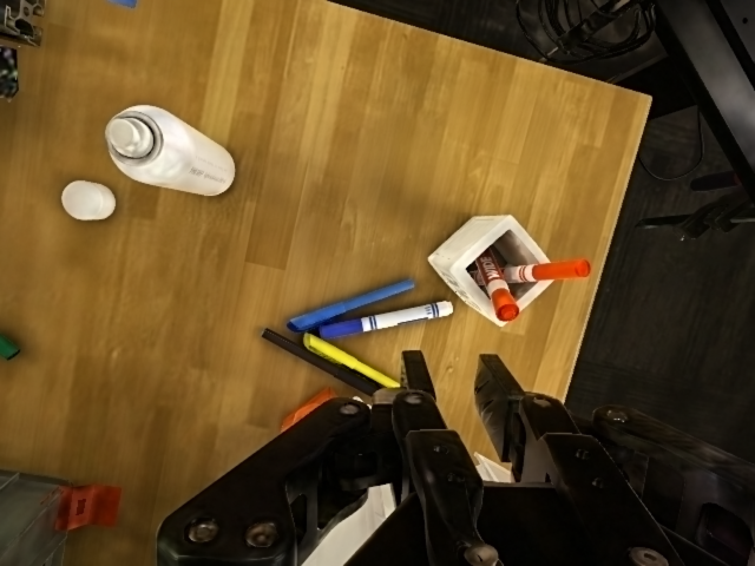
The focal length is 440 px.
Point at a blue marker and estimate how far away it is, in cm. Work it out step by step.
Position in the image: (408, 283)
Edge pixels: (344, 306), (414, 282)
Span in pixels = sqrt((414 - 344)**2 + (306 - 282)**2) = 74 px
Real span ~ 7.4 cm
Distance from the camera = focal length * real span / span in pixels = 440 * 7.4 / 74 = 44.0 cm
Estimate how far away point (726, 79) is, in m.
0.437
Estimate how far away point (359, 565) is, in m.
0.072
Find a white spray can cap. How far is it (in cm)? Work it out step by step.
Position in the image: (86, 198)
Edge pixels: (88, 181), (88, 219)
Span in pixels = 219 - 181 = 38 px
Real span ~ 3.3 cm
Distance from the camera = focal length * real span / span in pixels = 440 * 3.3 / 38 = 38.2 cm
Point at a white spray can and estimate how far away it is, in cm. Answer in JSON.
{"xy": [152, 130], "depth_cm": 26.2}
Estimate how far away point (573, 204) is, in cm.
45.6
